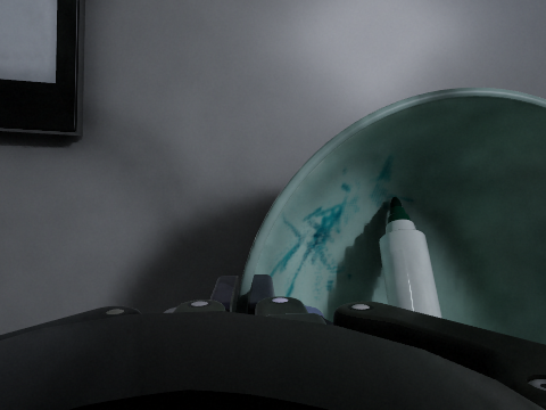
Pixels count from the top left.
Q: For the TCP to reach the marker, what translation is needed in the TCP frame? A rough figure will do. Reply in plain English.
A: To get to the marker: 6 centimeters to the right, 1 centimeter up and 2 centimeters forward.
